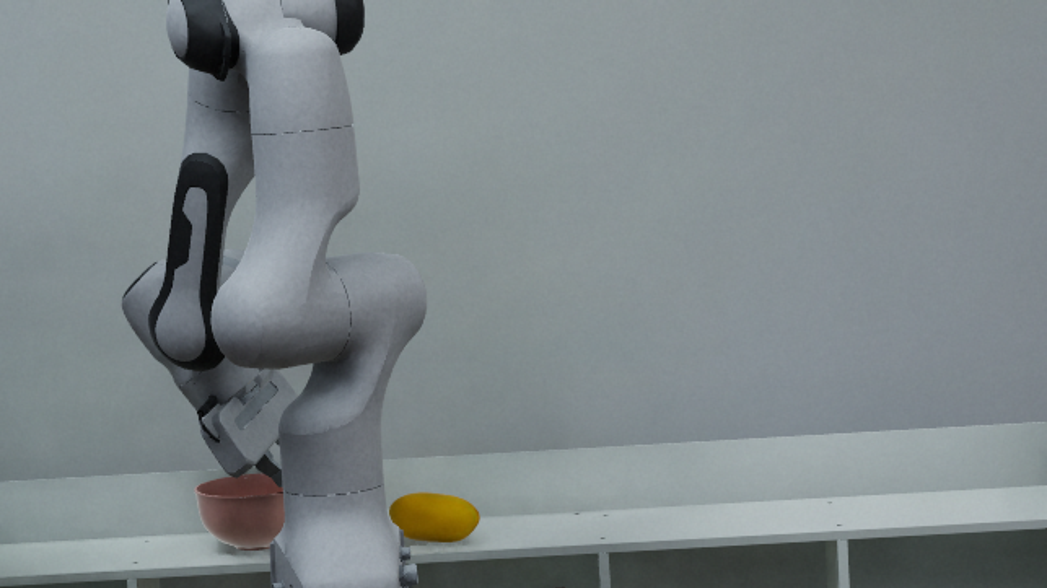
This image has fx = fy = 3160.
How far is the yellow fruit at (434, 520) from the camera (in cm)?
374.0
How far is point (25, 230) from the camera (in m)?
3.943
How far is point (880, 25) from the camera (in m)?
3.858
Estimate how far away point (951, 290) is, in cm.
390.8
